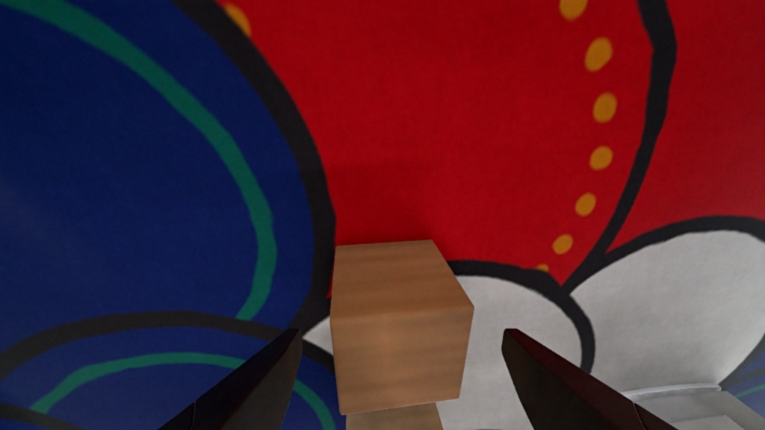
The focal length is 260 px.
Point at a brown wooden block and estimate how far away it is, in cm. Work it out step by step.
Position in the image: (383, 345)
Opposite edges: (331, 331), (473, 315)
Apparent span = sqrt((473 - 331)^2 + (331 - 315)^2) = 143 px
True span ≈ 4.9 cm
Distance = focal length * true span / apparent span = 260 * 4.9 / 143 = 8.9 cm
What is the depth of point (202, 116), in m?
0.10
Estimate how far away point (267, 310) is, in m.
0.14
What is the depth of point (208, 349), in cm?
14.5
